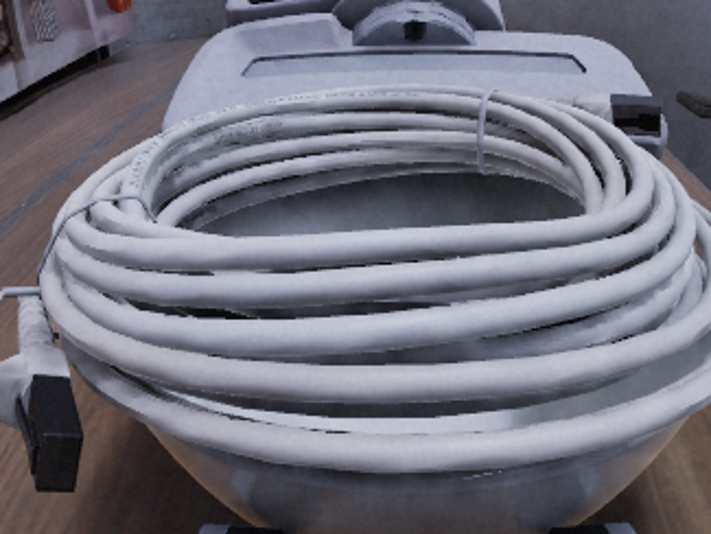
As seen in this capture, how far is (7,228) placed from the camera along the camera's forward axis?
1.229 ft

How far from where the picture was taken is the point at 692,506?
15.9 cm

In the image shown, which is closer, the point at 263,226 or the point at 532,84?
the point at 263,226

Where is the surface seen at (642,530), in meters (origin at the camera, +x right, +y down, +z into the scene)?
(0.080, 0.073, 0.154)

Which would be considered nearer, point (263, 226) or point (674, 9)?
point (263, 226)

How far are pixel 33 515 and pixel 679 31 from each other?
120.0 cm

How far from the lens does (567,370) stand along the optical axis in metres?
0.079

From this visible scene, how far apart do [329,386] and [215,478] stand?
3.4cm

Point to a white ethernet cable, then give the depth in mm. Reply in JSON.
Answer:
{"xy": [246, 331], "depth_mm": 81}

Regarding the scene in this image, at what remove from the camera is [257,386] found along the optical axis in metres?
0.078

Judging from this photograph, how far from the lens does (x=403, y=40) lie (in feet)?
0.852

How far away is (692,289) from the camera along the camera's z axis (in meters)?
0.113

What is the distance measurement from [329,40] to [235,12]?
47 mm

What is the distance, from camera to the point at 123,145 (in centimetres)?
51.0

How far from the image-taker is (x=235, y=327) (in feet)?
0.268

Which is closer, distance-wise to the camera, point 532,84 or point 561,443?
point 561,443

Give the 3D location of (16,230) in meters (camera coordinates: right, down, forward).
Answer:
(-0.218, -0.028, 0.370)

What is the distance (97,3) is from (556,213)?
912 millimetres
